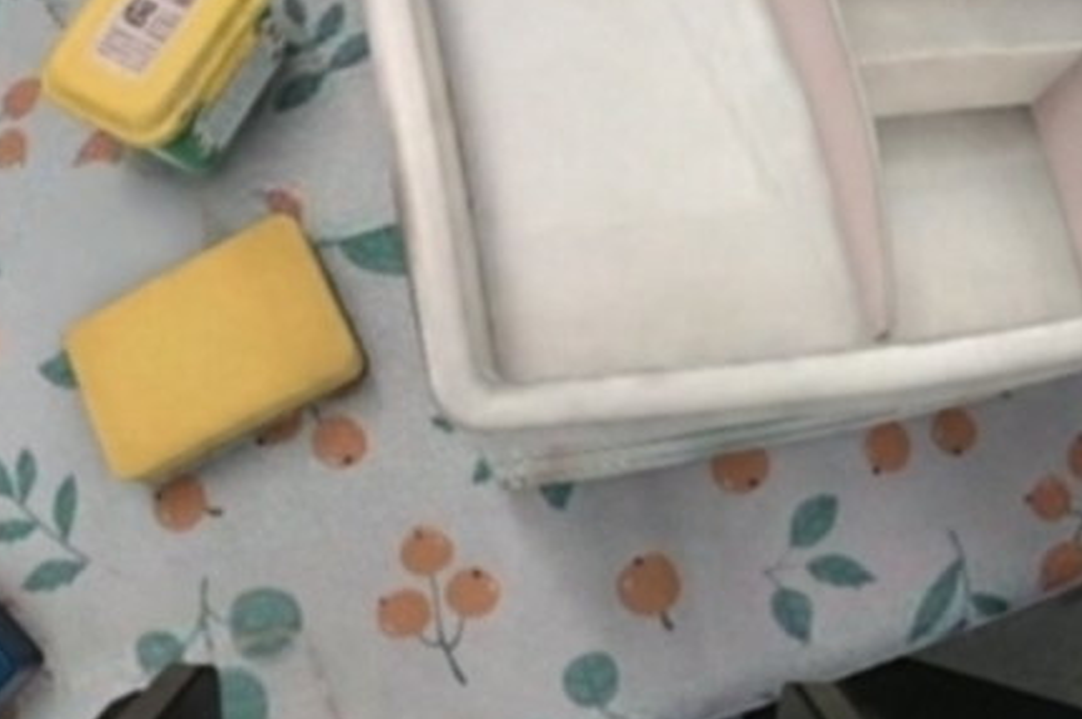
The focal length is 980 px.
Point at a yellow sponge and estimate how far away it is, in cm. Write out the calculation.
Pixel: (215, 370)
Edges: (169, 271), (253, 434)
Apparent span = √((253 - 169)² + (434 - 271)²) = 183 px
Real span ≈ 7.6 cm
Distance from the camera = focal length × real span / apparent span = 980 × 7.6 / 183 = 40.7 cm
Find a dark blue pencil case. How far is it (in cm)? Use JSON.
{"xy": [31, 664], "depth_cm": 38.8}
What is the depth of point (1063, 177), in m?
0.192
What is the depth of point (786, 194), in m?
0.200
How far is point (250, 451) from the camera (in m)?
0.404
